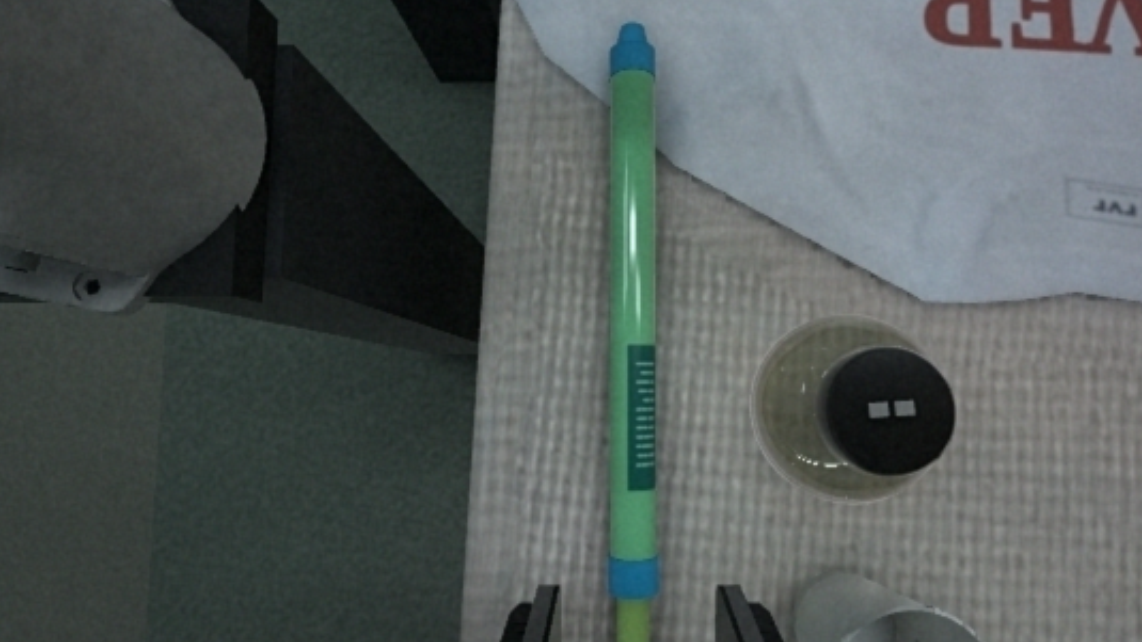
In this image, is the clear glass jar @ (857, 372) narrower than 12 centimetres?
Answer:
Yes
